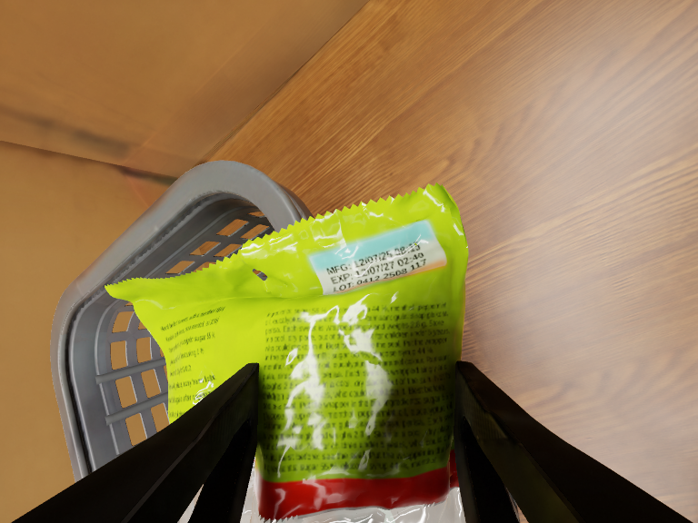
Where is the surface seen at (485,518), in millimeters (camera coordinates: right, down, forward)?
(30, 57, 72)

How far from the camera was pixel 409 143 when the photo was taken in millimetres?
423

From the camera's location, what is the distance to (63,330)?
28.5cm

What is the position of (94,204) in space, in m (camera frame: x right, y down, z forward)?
(-0.384, -0.086, 0.493)

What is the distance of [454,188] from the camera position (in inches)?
15.64

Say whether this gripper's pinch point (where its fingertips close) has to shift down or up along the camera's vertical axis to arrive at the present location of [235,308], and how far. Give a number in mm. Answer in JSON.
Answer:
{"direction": "up", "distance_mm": 19}

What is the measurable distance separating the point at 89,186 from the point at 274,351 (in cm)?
56.8

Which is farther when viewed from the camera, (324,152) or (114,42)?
(324,152)

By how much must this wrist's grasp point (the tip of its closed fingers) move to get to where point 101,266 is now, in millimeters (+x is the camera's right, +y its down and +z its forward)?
(-192, -32, 152)

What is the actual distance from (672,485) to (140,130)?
2.459ft

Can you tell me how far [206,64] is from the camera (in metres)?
0.430

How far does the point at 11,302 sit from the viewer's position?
371mm

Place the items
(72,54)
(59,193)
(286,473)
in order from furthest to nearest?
1. (59,193)
2. (72,54)
3. (286,473)

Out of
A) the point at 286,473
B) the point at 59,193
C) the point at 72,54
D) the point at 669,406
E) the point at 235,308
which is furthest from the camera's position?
the point at 59,193

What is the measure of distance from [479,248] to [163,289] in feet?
1.123

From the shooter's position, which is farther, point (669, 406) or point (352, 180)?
point (352, 180)

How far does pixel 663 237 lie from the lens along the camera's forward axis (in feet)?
1.013

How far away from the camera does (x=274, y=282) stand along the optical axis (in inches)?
4.38

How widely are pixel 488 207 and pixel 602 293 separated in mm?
143

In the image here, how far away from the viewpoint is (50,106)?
0.389 metres

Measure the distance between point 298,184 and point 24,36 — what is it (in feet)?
1.051

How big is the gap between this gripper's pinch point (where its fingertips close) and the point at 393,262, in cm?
3.8

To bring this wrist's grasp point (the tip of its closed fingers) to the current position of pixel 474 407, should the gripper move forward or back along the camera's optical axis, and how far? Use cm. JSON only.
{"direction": "back", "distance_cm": 2.6}

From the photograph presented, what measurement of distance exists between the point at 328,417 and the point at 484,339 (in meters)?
0.342

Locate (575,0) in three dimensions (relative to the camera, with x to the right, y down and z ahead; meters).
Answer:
(0.236, -0.272, 0.339)

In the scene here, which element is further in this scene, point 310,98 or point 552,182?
point 310,98

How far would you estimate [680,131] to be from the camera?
0.992 feet
